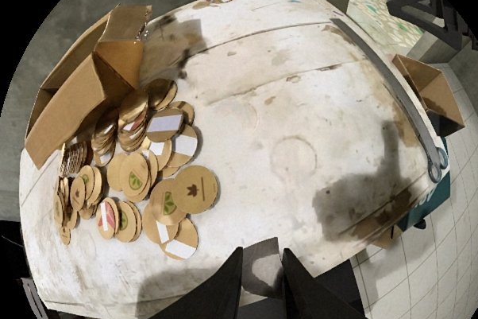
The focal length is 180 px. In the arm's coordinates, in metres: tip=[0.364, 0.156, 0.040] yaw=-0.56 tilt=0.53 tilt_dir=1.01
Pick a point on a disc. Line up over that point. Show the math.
Disc: at (203, 192)
Spot straight below the gripper: (262, 232)
Gap right in the image ≈ -0.065 m
Gap up in the image ≈ 0.040 m
Image right, in the arm's axes = (cos(yaw), sin(yaw)) = (cos(-0.56), sin(-0.56)) = (0.847, -0.531)
Image up, in the arm's axes = (-sin(yaw), cos(yaw)) = (0.531, 0.847)
Move = gap right × image right + gap up × image up = -0.065 × (0.847, -0.531) + 0.040 × (0.531, 0.847) = (-0.034, 0.068) m
Target = tip + move = (0.364, 0.156) + (-0.034, 0.068) = (0.330, 0.224) m
Distance to move = √((-0.034)² + 0.068²) = 0.076 m
Lined up already (within 0.02 m)? 0.076 ≥ 0.02, so no
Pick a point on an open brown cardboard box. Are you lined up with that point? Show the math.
Open brown cardboard box: at (74, 107)
Spot straight below the gripper: (262, 232)
Gap right in the image ≈ -0.248 m
Gap up in the image ≈ 0.130 m
Image right, in the arm's axes = (cos(yaw), sin(yaw)) = (cos(-0.56), sin(-0.56)) = (0.847, -0.531)
Image up, in the arm's axes = (-sin(yaw), cos(yaw)) = (0.531, 0.847)
Move = gap right × image right + gap up × image up = -0.248 × (0.847, -0.531) + 0.130 × (0.531, 0.847) = (-0.141, 0.242) m
Target = tip + move = (0.364, 0.156) + (-0.141, 0.242) = (0.223, 0.398) m
Distance to move = √((-0.141)² + 0.242²) = 0.280 m
Lined up (within 0.02 m)? 0.280 ≥ 0.02, so no
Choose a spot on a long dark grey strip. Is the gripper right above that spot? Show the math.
Long dark grey strip: at (368, 48)
Spot straight below the gripper: (262, 232)
Gap right in the image ≈ 0.188 m
Gap up in the image ≈ 0.299 m
Image right, in the arm's axes = (cos(yaw), sin(yaw)) = (cos(-0.56), sin(-0.56)) = (0.847, -0.531)
Image up, in the arm's axes = (-sin(yaw), cos(yaw)) = (0.531, 0.847)
Move = gap right × image right + gap up × image up = 0.188 × (0.847, -0.531) + 0.299 × (0.531, 0.847) = (0.318, 0.153) m
Target = tip + move = (0.364, 0.156) + (0.318, 0.153) = (0.682, 0.309) m
Distance to move = √(0.318² + 0.153²) = 0.353 m
Lined up (within 0.02 m)? 0.353 ≥ 0.02, so no
